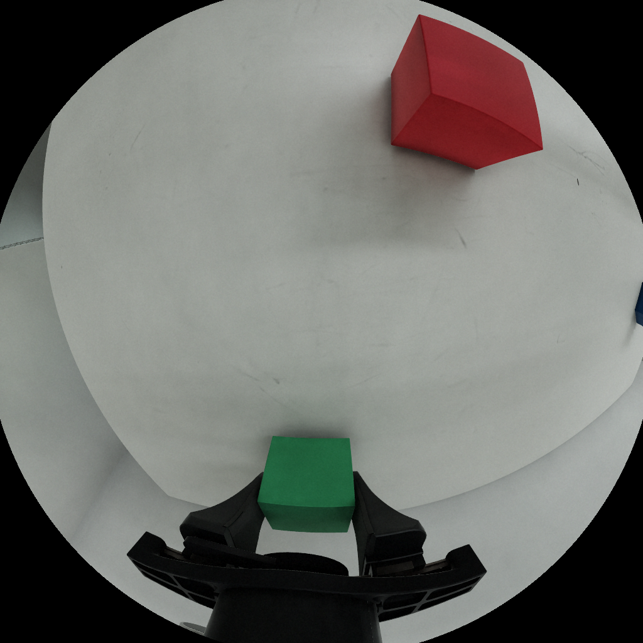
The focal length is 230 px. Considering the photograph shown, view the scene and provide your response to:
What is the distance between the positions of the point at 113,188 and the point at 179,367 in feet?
0.43

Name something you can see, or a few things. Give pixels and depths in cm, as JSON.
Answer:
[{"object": "green cube", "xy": [304, 493], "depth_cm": 9.7}, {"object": "red cube", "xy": [443, 101], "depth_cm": 4.0}]

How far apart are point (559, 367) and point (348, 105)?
260mm

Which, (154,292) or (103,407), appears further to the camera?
(103,407)

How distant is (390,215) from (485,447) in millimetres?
221

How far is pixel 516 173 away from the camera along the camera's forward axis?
8.3cm

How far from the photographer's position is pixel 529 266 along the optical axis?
0.10 metres

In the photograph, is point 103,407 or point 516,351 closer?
point 516,351

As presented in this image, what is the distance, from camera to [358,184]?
9.4 centimetres

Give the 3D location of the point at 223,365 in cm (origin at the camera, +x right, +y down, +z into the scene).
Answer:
(-5.9, 2.7, 12.9)

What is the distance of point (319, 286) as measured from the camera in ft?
0.37

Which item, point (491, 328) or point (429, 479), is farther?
point (429, 479)

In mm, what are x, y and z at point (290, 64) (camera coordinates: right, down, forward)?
(-17, -136, 67)

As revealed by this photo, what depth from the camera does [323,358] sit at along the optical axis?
12.6 centimetres

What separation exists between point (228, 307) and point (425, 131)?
0.12m

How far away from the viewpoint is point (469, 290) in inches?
4.33

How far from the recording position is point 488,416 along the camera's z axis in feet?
0.47

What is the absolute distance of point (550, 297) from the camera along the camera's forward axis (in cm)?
10.8
